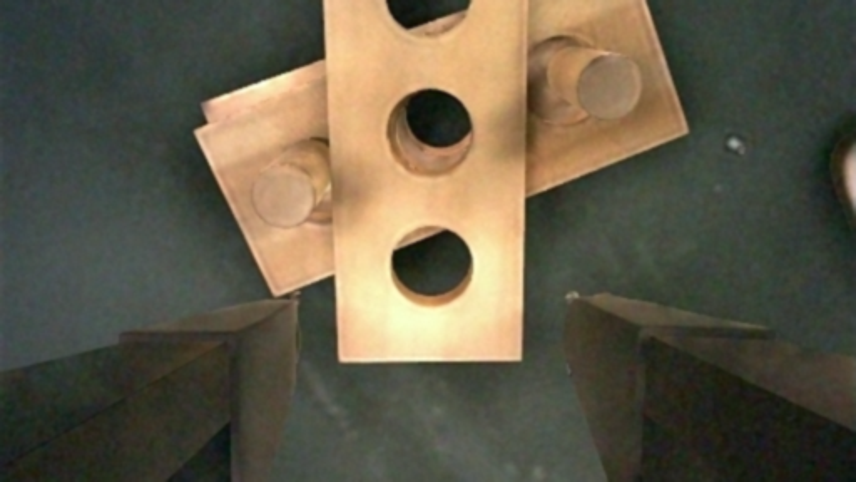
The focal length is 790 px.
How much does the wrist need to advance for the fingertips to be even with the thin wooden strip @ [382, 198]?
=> 0.8 cm.
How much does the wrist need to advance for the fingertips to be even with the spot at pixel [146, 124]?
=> 3.0 cm.
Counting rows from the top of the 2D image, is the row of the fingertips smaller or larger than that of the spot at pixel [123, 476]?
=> Smaller.
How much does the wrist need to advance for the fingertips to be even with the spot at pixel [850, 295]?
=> 2.4 cm.
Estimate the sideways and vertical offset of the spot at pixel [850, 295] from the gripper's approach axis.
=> 7.5 cm right, 1.2 cm down.
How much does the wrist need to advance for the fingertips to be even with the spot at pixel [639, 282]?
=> 2.4 cm.
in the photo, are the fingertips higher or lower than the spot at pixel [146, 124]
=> Lower.
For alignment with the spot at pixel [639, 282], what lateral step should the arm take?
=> 3.7 cm right.
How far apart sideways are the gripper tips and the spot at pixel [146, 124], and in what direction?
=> 4.8 cm left.
